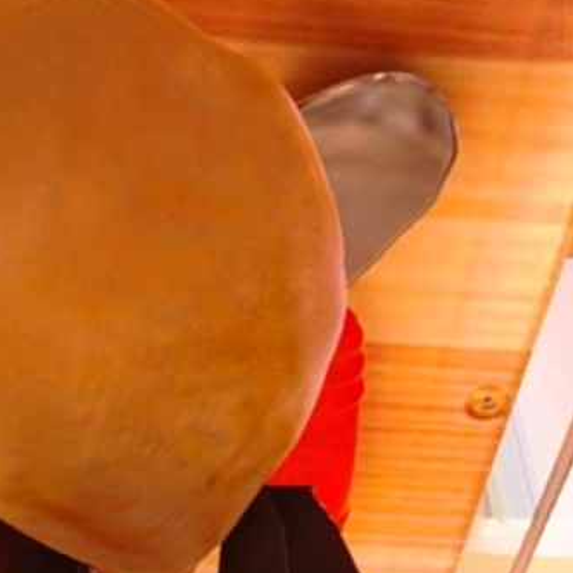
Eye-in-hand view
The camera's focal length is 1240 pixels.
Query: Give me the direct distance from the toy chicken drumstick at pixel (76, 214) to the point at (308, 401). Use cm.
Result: 3.6 centimetres.
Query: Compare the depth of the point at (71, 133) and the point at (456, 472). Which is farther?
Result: The point at (456, 472).
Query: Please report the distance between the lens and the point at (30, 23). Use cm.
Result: 9.1 centimetres.
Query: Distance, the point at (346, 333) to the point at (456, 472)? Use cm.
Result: 5.4 centimetres.
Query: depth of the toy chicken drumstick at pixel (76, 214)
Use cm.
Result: 8.9 centimetres.
